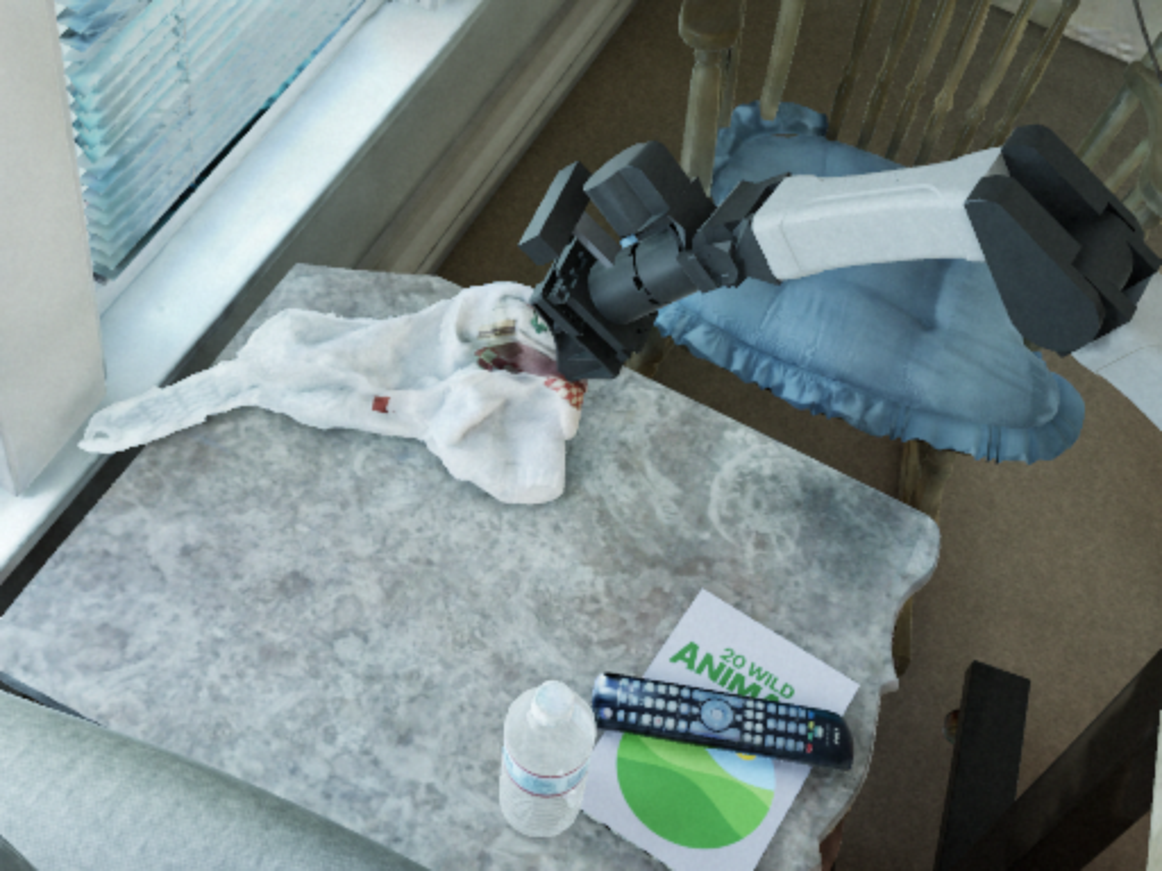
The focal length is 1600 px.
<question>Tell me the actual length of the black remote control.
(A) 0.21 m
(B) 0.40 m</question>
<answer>A</answer>
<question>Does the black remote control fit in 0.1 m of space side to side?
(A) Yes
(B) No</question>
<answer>A</answer>
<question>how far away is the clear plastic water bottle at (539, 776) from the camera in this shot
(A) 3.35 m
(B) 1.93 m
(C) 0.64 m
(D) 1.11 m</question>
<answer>D</answer>
